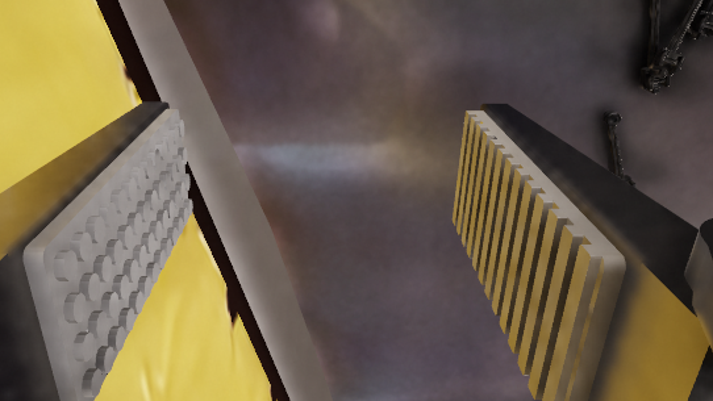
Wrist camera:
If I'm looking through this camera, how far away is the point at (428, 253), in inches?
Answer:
It's about 12.8 in away.
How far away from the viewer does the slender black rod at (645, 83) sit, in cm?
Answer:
The camera is 28.4 cm from the slender black rod at (645, 83).
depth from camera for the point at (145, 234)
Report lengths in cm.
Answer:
7.9 cm.
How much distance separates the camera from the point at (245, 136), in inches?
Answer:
It's 11.5 in away.
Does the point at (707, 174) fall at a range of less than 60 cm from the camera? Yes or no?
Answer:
Yes.
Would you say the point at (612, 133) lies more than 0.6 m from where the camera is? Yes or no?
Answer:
No.
